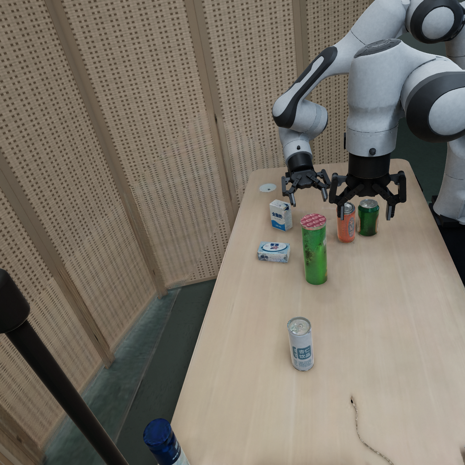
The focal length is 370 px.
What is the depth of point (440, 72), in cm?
53.0
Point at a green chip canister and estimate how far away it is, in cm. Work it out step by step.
Pixel: (320, 266)
Opposite edges: (303, 256), (326, 254)
Span in the image = √((326 - 303)² + (256 - 254)²) = 23 px
Actual span ≈ 6.5 cm
Distance from the camera = focal length × actual span / span in the image = 370 × 6.5 / 23 = 104.6 cm
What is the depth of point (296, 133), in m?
1.182
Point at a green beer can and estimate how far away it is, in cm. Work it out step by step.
Pixel: (365, 217)
Opposite edges: (367, 236), (368, 199)
Span in the image = √((368 - 367)² + (236 - 199)²) = 37 px
Actual span ≈ 12.5 cm
Distance from the camera = focal length × actual span / span in the image = 370 × 12.5 / 37 = 125.0 cm
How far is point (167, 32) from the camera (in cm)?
154.0
